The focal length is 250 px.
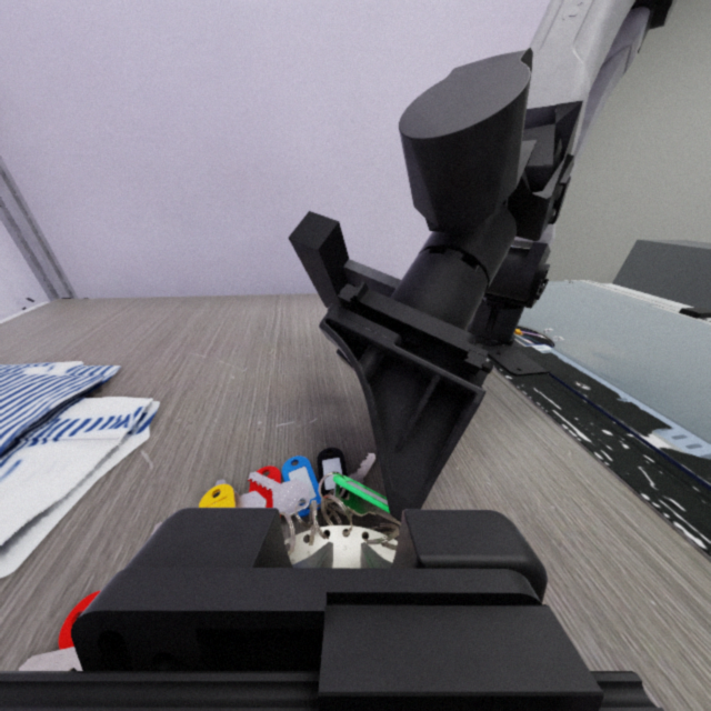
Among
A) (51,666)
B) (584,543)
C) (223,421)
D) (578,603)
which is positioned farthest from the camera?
(223,421)

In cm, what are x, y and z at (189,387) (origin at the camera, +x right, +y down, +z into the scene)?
(-18.5, 3.5, 28.3)

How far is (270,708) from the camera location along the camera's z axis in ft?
0.09

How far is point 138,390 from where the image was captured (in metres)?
0.28

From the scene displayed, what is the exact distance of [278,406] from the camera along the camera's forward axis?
0.865ft

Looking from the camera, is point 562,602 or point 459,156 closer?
point 459,156

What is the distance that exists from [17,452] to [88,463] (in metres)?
0.06

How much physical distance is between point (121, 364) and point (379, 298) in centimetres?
34.5

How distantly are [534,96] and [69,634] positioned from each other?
0.42 m

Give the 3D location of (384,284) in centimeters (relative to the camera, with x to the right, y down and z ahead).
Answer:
(2.2, -5.2, 18.6)

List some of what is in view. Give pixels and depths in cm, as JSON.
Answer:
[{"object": "green plastic key tag", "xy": [344, 481], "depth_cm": 15.2}, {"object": "blue plastic key tag", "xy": [303, 466], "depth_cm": 20.2}]

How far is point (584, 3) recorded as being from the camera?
176mm

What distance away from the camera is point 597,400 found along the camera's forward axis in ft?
0.93

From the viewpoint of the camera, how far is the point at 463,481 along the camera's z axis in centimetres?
20.1

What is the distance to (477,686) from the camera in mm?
26

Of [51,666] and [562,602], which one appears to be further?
[562,602]

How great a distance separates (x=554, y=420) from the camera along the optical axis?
0.26 m

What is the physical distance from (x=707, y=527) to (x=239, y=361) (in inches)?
17.22
